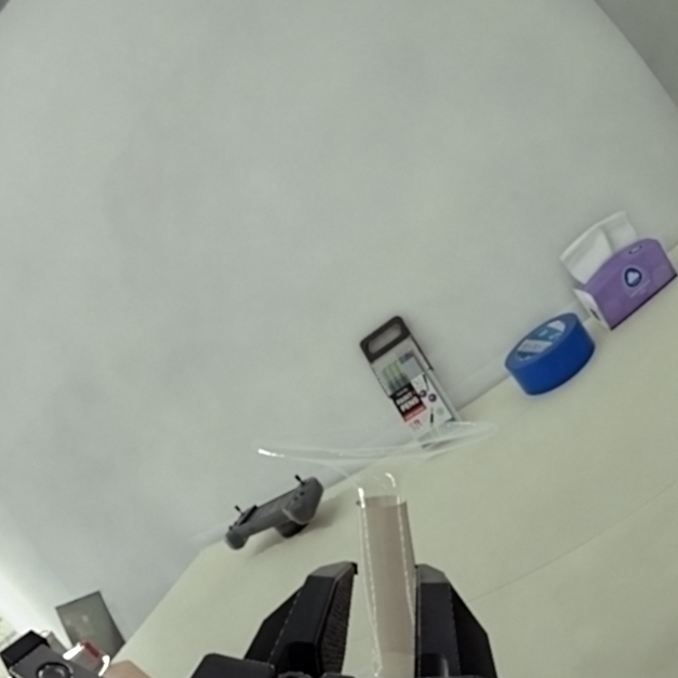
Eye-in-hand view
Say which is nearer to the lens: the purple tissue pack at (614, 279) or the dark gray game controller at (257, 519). Out of the purple tissue pack at (614, 279) and the dark gray game controller at (257, 519), closest to the camera is the purple tissue pack.
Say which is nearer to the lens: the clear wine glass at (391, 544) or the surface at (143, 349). Out of the clear wine glass at (391, 544) and the surface at (143, 349), closest to the camera is the clear wine glass at (391, 544).
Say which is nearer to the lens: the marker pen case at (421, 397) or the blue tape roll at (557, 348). Out of the marker pen case at (421, 397) and the blue tape roll at (557, 348), closest to the camera is the blue tape roll.
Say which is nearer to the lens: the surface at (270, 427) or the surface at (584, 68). Out of the surface at (270, 427) and the surface at (584, 68), closest to the camera is the surface at (584, 68).
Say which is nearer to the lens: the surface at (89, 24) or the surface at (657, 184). Out of the surface at (89, 24) and the surface at (657, 184), closest to the camera is the surface at (657, 184).
